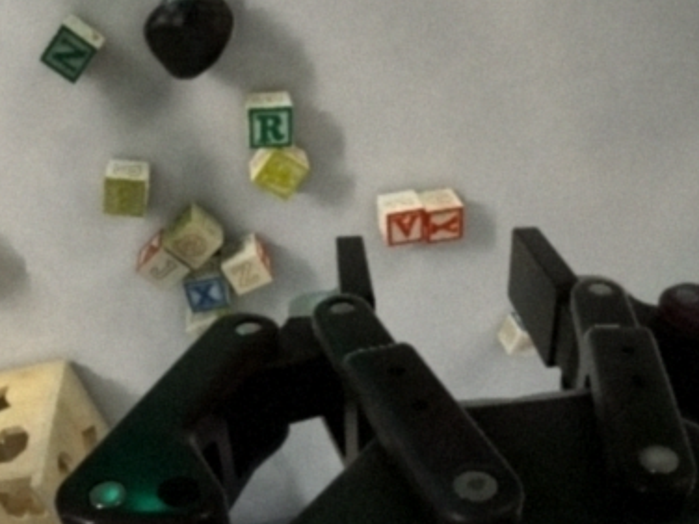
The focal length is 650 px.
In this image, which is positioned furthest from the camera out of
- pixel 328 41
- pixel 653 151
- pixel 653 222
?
pixel 653 222

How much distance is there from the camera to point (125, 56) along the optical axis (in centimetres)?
40.5

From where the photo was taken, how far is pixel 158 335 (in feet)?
1.773

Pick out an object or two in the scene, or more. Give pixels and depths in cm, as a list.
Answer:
- red letter block (398, 218): 48.2 cm
- yellow letter block (277, 173): 44.3 cm

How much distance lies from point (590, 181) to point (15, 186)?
1.545 ft

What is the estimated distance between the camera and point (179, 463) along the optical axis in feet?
0.283

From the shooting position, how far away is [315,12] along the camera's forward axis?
41.4 centimetres

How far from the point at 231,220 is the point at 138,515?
42.5 centimetres

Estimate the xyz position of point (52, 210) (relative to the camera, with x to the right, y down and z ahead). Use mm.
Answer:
(-226, -35, 457)

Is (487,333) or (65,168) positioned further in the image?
(487,333)

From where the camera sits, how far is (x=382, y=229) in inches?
19.94

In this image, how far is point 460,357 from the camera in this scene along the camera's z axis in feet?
2.044

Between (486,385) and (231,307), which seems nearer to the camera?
(231,307)

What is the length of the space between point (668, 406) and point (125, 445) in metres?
0.080

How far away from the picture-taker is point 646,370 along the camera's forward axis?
9.5 centimetres

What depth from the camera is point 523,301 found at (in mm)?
163

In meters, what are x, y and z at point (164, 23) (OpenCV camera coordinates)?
(-0.110, -0.139, 0.353)

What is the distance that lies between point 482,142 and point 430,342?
20.3 centimetres
